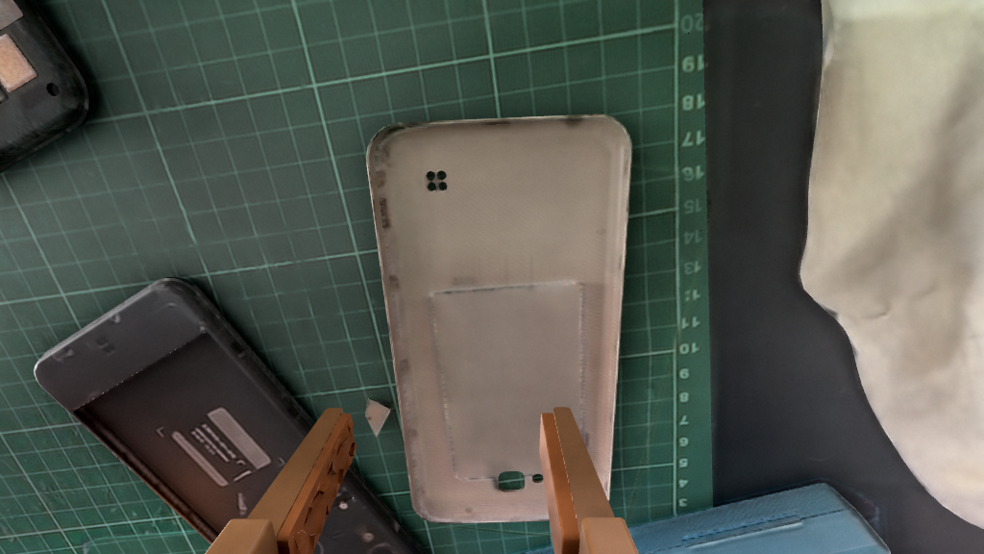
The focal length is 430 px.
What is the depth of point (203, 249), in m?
0.138
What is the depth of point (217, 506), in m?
0.168
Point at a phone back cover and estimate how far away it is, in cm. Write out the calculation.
Position in the image: (475, 328)
Opposite edges: (388, 325), (621, 315)
Apparent size = √((621 − 388)² + (325 − 315)²) = 233 px
True size ≈ 7.7 cm
Depth = focal length × true size ÷ apparent size = 430 × 7.7 ÷ 233 = 14.2 cm
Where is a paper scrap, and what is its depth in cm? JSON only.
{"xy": [374, 412], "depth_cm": 15.5}
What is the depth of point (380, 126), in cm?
12.5
